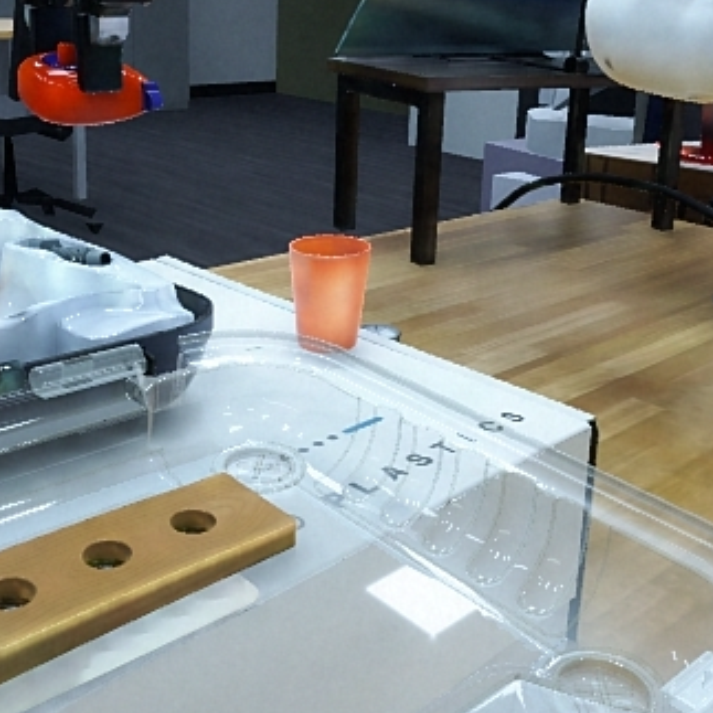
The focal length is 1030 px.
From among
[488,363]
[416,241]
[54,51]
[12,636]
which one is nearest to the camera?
[12,636]

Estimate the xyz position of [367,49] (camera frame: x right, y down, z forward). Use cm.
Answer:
(1.3, -34.2, 111.6)

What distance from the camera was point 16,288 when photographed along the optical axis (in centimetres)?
48.7

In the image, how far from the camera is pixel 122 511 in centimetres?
33.6

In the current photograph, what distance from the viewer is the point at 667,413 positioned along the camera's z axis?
73.9 cm

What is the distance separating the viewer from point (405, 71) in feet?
3.35

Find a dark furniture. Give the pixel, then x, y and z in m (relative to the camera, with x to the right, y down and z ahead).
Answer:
[400,78], at (0.045, -0.282, 1.019)

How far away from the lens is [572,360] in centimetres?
82.9

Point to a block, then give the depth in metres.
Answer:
(51,575), 0.303 metres

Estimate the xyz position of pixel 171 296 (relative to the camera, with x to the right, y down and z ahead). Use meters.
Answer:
(-0.081, -0.027, 0.453)

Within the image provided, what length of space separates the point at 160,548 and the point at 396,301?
2.144 feet

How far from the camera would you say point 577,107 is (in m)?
1.32

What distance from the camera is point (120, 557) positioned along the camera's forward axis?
1.061 ft

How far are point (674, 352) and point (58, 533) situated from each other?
643 mm

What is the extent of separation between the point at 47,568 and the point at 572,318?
2.257 ft

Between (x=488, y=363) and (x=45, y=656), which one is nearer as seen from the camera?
(x=45, y=656)

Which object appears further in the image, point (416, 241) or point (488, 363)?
point (416, 241)

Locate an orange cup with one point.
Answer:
(336,312)

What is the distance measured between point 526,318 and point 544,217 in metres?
0.41

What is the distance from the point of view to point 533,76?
1.05 m
